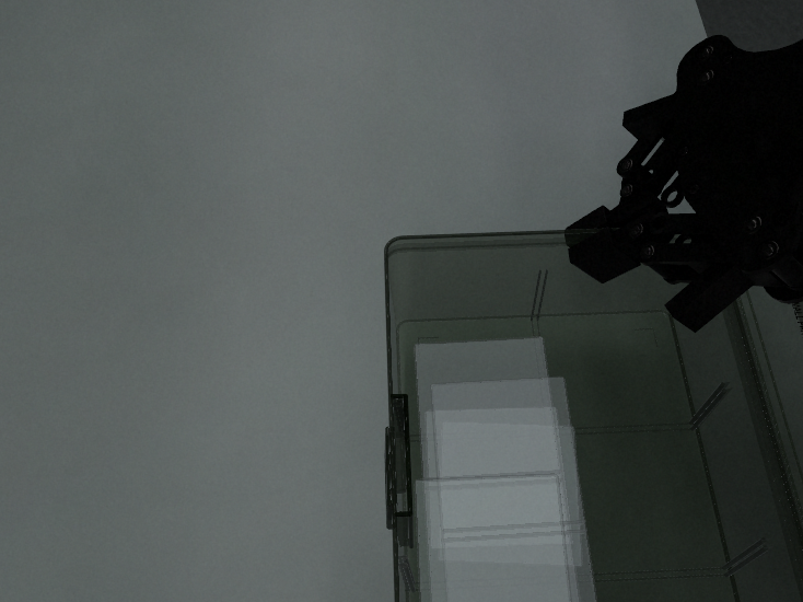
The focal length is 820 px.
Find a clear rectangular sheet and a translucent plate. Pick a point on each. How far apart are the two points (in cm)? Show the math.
Clear rectangular sheet: at (500, 444), depth ≈ 27.9 cm
Translucent plate: at (523, 591), depth ≈ 25.8 cm
Difference in the image plane ≈ 4.4 cm
Depth difference = 27.9 − 25.8 = 2.1 cm
Straight-line distance = √(difference in the image plane² + depth difference²) = √(4.4² + 2.1²) = 4.9 cm
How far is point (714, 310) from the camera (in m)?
0.251
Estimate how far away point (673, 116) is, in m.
0.272
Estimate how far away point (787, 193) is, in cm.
22.8
